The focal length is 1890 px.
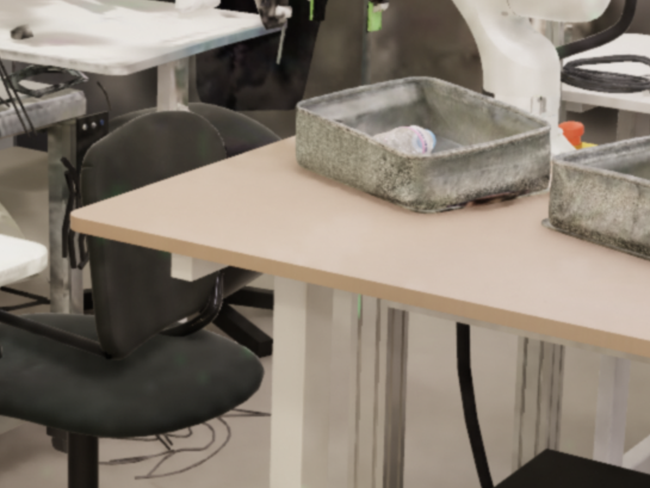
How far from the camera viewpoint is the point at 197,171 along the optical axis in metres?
2.438

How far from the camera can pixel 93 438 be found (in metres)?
3.017

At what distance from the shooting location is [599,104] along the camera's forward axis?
3.120m

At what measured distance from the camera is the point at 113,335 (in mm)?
2846

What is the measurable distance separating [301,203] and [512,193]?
10.25 inches

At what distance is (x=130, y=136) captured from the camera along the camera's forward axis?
2934 mm

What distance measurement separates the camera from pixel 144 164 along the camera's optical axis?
2957mm

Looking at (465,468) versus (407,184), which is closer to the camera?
(407,184)

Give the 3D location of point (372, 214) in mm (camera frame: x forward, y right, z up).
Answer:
(2267, 57, 36)

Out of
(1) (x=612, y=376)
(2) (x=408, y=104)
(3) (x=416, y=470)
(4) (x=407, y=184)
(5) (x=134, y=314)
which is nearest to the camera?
(4) (x=407, y=184)

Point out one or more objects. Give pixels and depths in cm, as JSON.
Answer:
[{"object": "grey fabric basket", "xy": [466, 124], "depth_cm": 249.9}, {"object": "office chair", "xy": [132, 394], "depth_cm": 282.6}]

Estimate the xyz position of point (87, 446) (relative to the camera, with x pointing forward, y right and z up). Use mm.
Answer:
(3014, -377, -322)

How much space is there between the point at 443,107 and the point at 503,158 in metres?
0.250

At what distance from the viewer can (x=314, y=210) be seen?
2275mm

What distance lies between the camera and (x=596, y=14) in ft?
8.646

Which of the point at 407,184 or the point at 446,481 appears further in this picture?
the point at 446,481

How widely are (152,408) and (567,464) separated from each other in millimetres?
744

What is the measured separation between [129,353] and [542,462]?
723 mm
